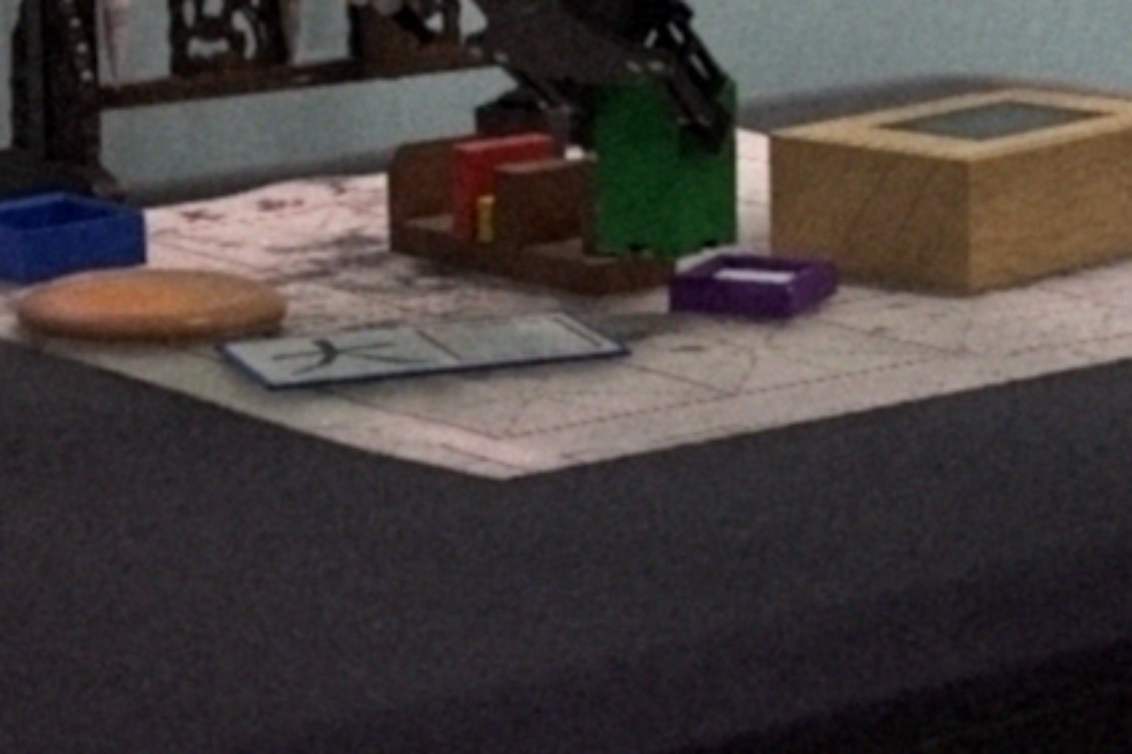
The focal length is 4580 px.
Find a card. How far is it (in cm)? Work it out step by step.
Position in the image: (376, 363)
Edges: (239, 368), (605, 333)
Apparent span = sqrt((605 - 239)^2 + (368 - 333)^2) = 368 px
Real span: about 13.7 cm
Distance = focal length * real span / apparent span = 4580 * 13.7 / 368 = 170.5 cm
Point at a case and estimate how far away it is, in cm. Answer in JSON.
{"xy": [1101, 186], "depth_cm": 180.8}
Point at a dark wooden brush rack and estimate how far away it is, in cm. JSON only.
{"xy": [38, 36], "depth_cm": 191.3}
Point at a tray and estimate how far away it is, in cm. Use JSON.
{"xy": [81, 226], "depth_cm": 180.7}
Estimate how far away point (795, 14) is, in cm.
233.6
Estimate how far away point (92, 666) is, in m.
1.279
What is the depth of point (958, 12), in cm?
240.6
